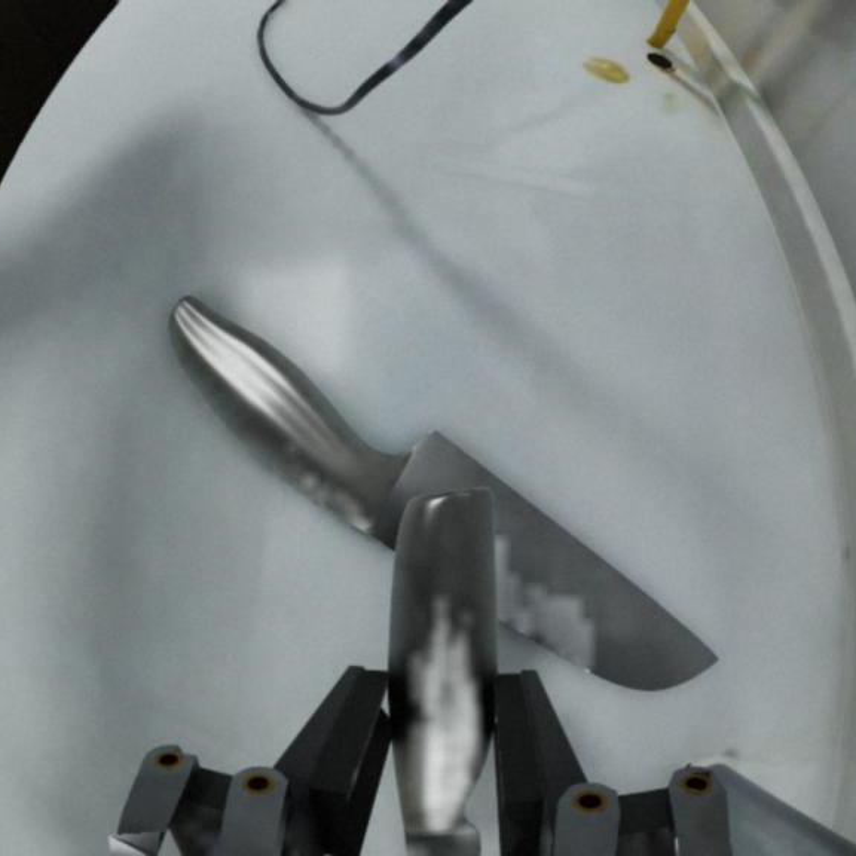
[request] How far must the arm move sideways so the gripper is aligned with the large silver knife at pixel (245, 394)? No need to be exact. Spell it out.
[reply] eight centimetres to the left
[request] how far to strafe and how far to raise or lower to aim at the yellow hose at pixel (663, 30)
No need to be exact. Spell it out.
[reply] sixteen centimetres to the right; thirty-nine centimetres up
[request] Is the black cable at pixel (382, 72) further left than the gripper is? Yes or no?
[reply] yes
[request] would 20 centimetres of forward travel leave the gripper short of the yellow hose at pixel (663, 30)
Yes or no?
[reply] no
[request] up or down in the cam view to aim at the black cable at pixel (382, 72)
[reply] up
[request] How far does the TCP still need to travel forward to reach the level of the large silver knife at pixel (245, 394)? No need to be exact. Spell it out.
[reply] six centimetres
